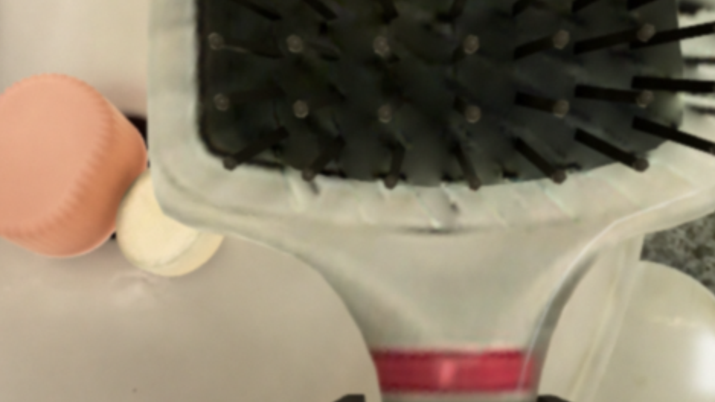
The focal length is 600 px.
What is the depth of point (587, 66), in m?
0.079
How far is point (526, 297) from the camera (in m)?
0.079
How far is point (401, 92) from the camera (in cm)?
7.8
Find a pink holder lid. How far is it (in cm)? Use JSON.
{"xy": [70, 146], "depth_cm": 21.4}
